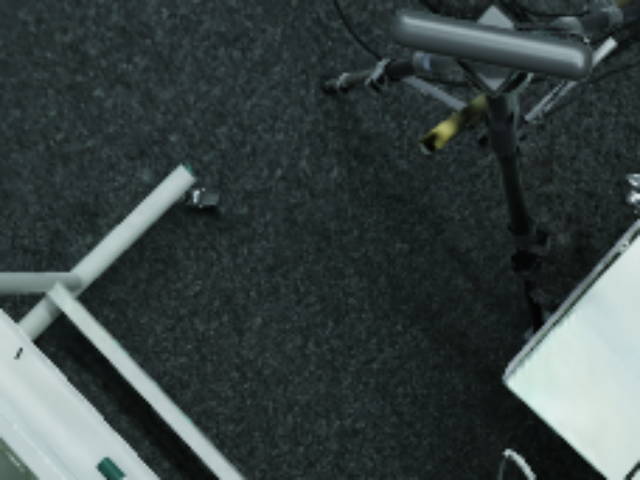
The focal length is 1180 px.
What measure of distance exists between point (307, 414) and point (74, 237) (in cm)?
52.2

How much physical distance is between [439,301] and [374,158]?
272 millimetres

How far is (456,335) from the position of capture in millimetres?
2014

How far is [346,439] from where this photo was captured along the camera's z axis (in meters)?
2.049

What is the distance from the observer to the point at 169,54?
2.127m

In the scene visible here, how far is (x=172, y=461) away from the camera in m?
2.111

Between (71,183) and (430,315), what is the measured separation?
68.3 cm

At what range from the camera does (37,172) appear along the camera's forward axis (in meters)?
2.172

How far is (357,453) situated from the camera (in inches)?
80.49

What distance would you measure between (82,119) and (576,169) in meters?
0.878

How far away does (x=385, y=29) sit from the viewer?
205.0 cm

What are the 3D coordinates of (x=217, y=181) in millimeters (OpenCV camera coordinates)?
(-178, -103, 2105)

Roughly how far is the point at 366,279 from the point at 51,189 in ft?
1.930

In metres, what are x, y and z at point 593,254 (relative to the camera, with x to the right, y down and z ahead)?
(0.464, 0.024, 1.970)

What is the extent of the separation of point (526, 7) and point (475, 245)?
41.8 centimetres

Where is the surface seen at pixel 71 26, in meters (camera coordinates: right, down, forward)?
(-0.439, -0.380, 2.165)

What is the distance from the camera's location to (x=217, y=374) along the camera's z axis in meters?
2.098

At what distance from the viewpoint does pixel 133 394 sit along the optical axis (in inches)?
83.77
